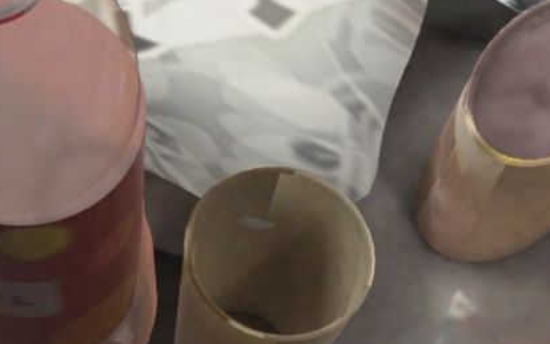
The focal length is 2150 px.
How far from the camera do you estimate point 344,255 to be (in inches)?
31.00

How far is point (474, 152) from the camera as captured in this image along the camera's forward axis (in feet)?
2.767

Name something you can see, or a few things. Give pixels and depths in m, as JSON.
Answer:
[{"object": "tumbler", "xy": [275, 318], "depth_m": 0.873}, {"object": "translucent pink bottle", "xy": [23, 108], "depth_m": 0.632}]

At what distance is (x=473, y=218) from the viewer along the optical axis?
0.873 m

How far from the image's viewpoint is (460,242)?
0.889m

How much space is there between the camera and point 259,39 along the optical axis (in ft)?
2.740

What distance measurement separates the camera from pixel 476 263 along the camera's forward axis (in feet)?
2.964

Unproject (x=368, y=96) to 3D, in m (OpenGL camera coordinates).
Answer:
(0.037, 0.030, -0.847)

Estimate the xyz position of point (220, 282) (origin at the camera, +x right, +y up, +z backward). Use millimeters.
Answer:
(-22, -44, -852)

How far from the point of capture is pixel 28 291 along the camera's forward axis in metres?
0.727

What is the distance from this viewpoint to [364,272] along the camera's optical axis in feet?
2.498
